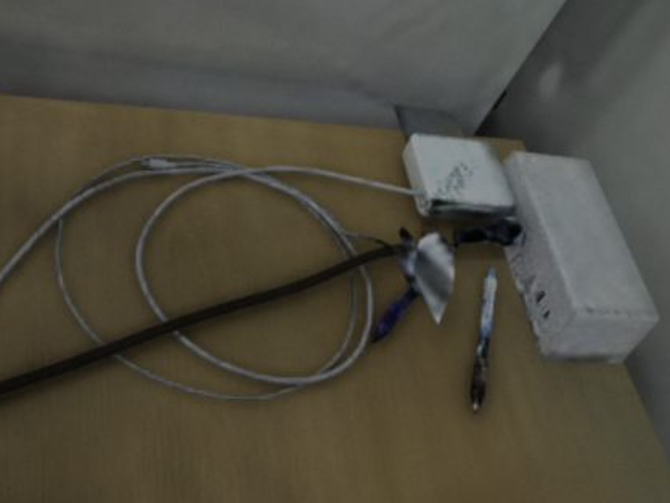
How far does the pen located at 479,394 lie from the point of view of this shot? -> roughly 614 millimeters
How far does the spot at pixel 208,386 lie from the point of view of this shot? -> roughly 550 millimeters
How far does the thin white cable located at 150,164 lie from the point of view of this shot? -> roughly 637 millimeters
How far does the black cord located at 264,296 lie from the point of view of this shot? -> roughly 594 millimeters
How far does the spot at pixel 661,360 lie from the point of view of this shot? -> roughly 785 millimeters
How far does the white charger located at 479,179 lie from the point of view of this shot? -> roughly 719 millimeters
